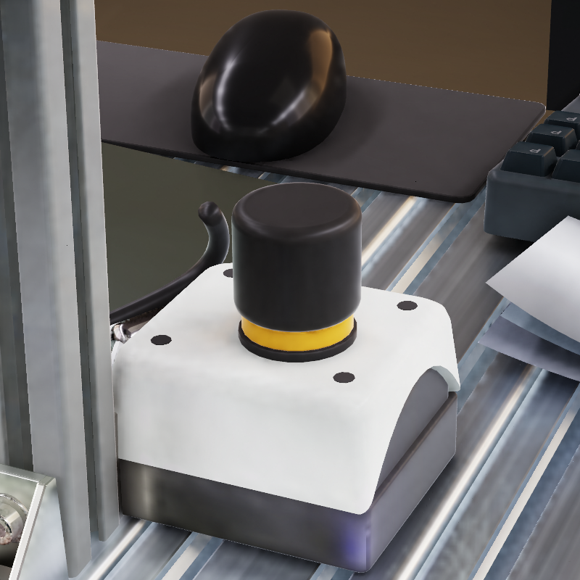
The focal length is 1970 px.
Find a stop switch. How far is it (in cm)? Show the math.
Pixel: (328, 428)
Edges: (250, 545), (338, 188)
Size in pixels = sqrt((338 - 250)^2 + (545 - 188)^2) = 368 px
True size ≈ 10.3 cm
Distance from the camera = focal length * true size / size in pixels = 1970 * 10.3 / 368 = 55.1 cm
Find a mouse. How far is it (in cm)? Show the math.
Pixel: (289, 72)
Edges: (195, 85), (346, 85)
Size in pixels = 346 - 195 = 151 px
True size ≈ 6.6 cm
Distance from the camera = focal length * true size / size in pixels = 1970 * 6.6 / 151 = 86.1 cm
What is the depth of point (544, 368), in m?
0.618
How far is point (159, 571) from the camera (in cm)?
54.5
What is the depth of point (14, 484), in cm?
52.8
